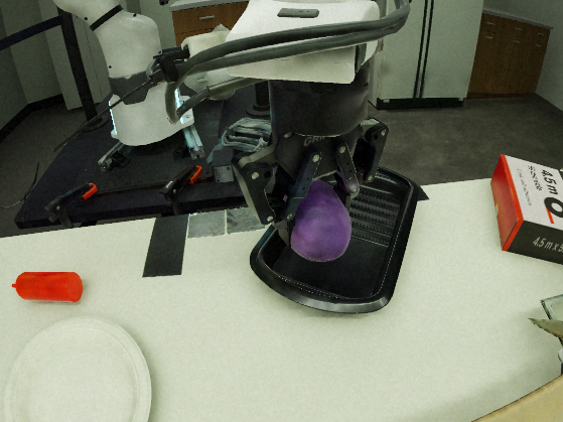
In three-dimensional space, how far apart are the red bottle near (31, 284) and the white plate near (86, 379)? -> About 14.0cm
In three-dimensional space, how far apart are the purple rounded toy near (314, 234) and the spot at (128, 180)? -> About 43.2cm
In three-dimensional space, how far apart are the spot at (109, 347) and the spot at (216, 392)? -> About 12.3cm
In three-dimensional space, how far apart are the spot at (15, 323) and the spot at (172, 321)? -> About 22.3cm
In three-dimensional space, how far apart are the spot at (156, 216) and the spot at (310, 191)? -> About 147.6cm
